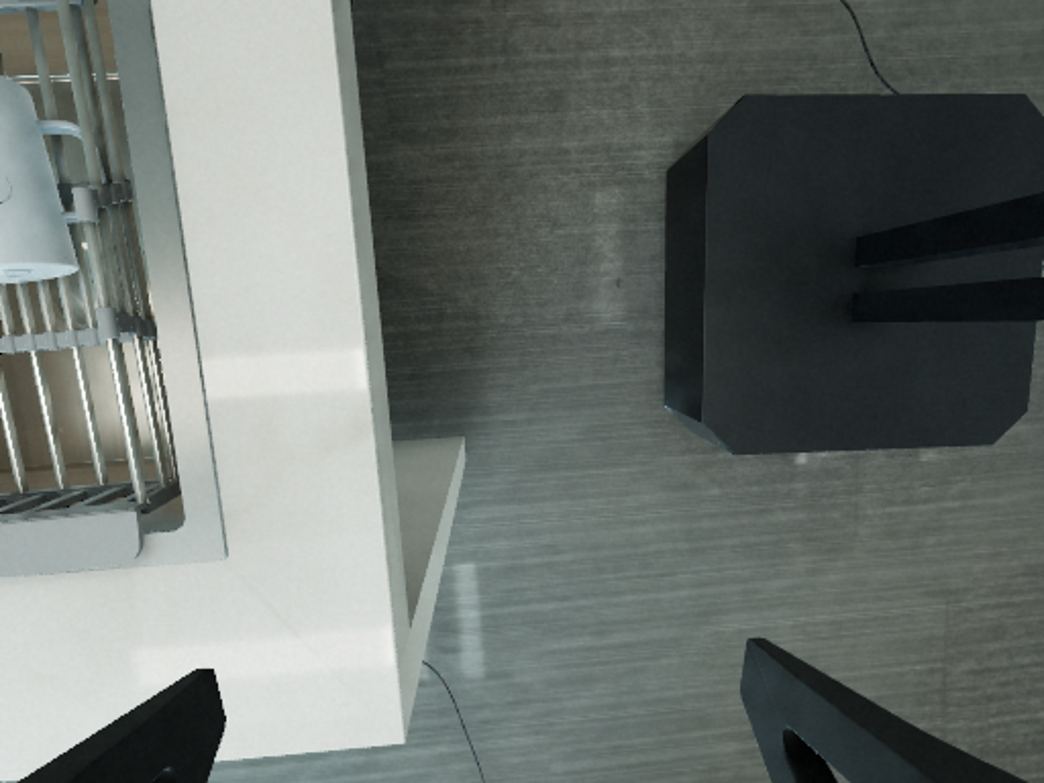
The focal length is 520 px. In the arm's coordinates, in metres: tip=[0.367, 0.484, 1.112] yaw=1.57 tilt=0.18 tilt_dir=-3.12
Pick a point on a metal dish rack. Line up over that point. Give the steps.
Metal dish rack: at (39, 541)
Going straight down, the gripper lands at: (494, 355)
Offset right in the picture ~ -0.292 m
Offset up in the picture ~ -0.064 m
Picture right, in the arm's axes = (cos(yaw), sin(yaw)) = (cos(1.57), sin(1.57)) = (0.001, 1.000)
Picture up, in the arm's axes = (-sin(yaw), cos(yaw)) = (-1.000, 0.001)
Move = offset right * picture right + offset up * picture up = -0.292 * (0.001, 1.000) + (-0.064) * (-1.000, 0.001) = (0.064, -0.292) m
Goal = tip + move = (0.367, 0.484) + (0.064, -0.292) = (0.431, 0.192) m
Length of the move = sqrt(0.064**2 + (-0.292)**2) = 0.299 m
Lined up before moving (within 0.02 m)? 0.299 >= 0.02, so no
